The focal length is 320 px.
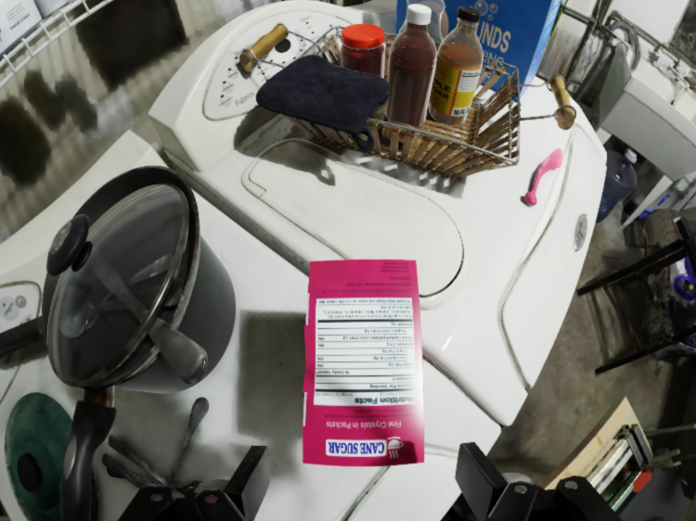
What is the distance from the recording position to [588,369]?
1.116 metres

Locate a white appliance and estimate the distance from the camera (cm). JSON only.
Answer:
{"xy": [539, 323], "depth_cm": 37.1}

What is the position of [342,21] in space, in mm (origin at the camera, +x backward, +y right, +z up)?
(-487, -9, 458)

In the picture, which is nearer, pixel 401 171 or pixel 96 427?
pixel 96 427

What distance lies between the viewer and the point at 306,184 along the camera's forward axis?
0.399 meters

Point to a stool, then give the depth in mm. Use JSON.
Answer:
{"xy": [677, 248], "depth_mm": 685}

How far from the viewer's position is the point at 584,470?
332mm

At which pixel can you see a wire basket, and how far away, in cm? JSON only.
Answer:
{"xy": [454, 153], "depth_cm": 42.7}

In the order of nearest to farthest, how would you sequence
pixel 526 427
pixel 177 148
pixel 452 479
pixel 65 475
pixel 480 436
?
pixel 65 475 < pixel 452 479 < pixel 480 436 < pixel 177 148 < pixel 526 427

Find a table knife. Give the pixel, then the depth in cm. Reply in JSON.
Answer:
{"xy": [174, 341], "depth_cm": 15.7}

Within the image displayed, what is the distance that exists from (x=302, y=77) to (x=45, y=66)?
0.524 m

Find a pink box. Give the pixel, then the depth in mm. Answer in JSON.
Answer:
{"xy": [342, 342], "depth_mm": 173}

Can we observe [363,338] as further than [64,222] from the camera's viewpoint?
No

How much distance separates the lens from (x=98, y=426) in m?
0.153

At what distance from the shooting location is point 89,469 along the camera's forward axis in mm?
134

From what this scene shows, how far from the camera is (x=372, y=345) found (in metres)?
0.172

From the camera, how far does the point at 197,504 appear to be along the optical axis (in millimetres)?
70

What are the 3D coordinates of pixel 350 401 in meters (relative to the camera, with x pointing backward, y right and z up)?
(-0.159, 0.001, -0.077)

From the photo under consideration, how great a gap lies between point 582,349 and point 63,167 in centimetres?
194.9

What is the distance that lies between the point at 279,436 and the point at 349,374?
17.4 centimetres

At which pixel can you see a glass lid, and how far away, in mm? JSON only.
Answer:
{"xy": [108, 278], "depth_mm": 166}

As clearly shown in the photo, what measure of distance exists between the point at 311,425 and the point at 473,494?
0.093 metres

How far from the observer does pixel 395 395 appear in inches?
6.31
